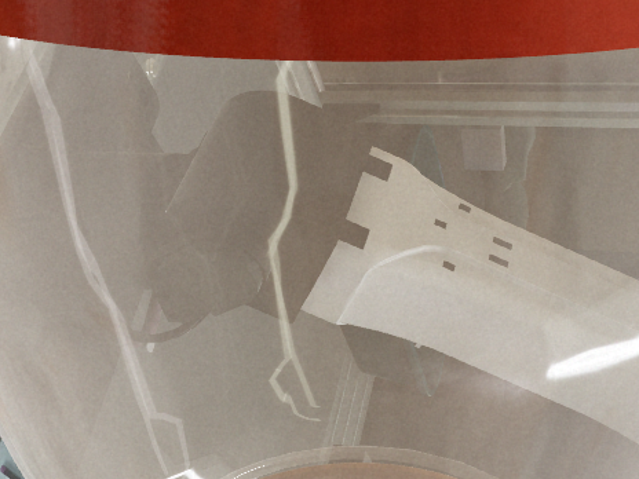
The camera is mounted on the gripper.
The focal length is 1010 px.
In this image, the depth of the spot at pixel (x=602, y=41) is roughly 4 cm.
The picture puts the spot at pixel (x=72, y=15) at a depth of 4 cm.
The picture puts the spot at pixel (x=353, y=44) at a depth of 4 cm.
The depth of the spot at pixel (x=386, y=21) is 3 cm.
